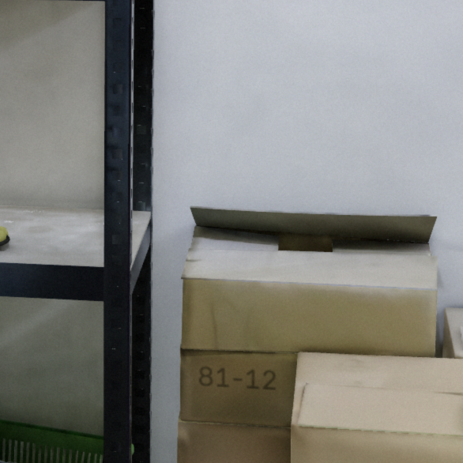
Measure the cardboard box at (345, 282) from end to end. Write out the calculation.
Actual size ≈ 35.1 cm
Opposite edges: (181, 277), (436, 286)
Size in the image = √((436 - 181)² + (286 - 277)²) = 255 px
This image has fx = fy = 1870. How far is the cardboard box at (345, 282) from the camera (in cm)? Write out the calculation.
Depth = focal length × actual size / size in the image = 1870 × 35.1 / 255 = 257.4 cm
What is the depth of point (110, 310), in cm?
258.9
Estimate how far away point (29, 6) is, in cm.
284.6
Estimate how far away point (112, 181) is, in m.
2.556
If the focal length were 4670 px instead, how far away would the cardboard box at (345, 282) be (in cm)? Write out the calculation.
Depth = focal length × actual size / size in the image = 4670 × 35.1 / 255 = 642.8 cm
